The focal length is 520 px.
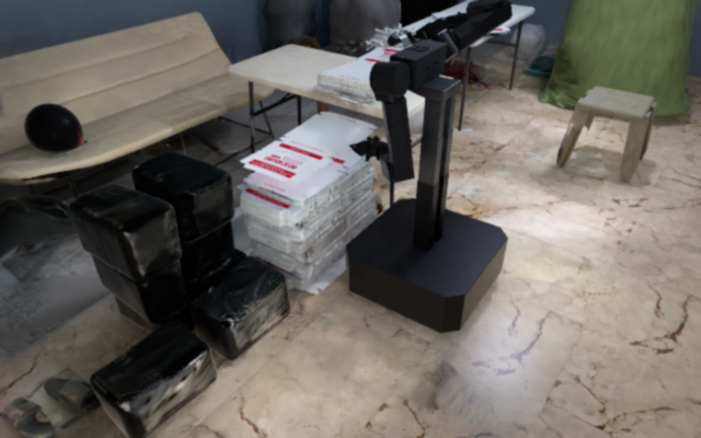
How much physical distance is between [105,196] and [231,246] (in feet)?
1.89

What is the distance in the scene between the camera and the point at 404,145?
78.97 inches

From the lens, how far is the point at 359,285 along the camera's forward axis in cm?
242.9

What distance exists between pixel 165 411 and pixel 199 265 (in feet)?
2.00

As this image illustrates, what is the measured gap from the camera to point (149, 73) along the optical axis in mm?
3576

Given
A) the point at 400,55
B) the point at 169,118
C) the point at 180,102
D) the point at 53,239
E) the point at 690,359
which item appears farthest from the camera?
the point at 180,102

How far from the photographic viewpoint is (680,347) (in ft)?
7.33

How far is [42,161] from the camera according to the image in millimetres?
2786

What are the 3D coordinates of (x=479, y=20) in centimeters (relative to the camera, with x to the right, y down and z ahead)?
(54.4, -84.0, 220.8)

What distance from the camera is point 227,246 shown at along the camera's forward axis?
2.35m

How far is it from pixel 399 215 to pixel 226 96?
1.62 metres

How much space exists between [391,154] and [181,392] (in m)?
1.19

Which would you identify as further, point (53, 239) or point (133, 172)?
point (53, 239)

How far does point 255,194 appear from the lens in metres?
2.37

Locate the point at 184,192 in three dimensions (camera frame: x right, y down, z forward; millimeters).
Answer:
(-643, -104, 2026)

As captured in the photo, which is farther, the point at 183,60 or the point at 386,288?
the point at 183,60

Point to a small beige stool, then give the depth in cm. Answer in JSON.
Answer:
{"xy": [636, 145], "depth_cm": 326.8}

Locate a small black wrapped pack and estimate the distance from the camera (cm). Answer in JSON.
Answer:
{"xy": [142, 369], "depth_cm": 188.5}

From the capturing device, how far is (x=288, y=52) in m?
3.31
